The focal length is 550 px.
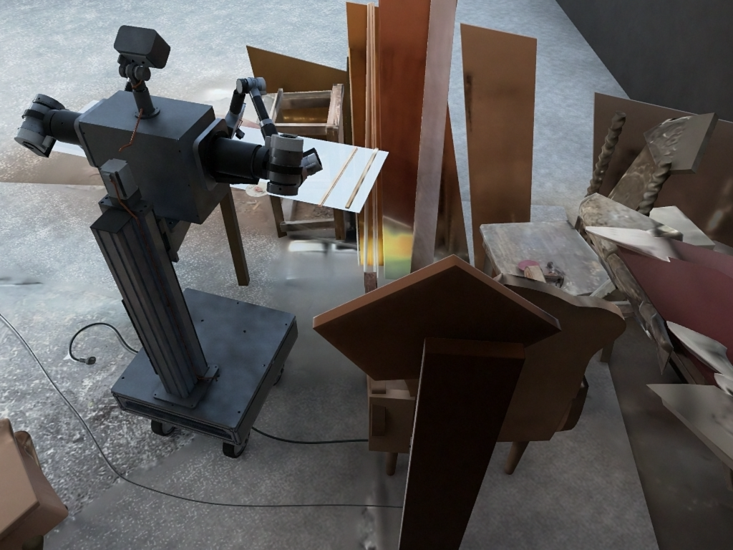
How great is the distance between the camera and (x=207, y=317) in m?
2.243

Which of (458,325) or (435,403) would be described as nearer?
(458,325)

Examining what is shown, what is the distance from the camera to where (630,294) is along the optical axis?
1.535 metres

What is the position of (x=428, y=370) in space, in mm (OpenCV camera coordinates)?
(128, 198, 1147)

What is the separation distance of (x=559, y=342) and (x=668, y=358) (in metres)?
0.252

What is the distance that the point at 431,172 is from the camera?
7.696ft

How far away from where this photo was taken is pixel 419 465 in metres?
1.452

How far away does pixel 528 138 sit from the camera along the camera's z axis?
241.5 centimetres

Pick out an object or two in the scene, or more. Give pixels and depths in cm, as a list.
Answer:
- brown plank (427, 170): 234.4 cm

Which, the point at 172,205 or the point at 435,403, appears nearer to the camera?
the point at 435,403

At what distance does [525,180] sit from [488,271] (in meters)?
0.445

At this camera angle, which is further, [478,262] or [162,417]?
[478,262]

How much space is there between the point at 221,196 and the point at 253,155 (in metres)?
0.262

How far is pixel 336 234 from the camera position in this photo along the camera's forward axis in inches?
121.57

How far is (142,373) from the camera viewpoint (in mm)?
2052

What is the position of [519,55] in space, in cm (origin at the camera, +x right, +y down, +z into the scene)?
(61.6, -88.5, 223.1)

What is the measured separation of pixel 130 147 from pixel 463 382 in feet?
3.424

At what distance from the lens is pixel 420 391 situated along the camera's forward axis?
3.954 feet
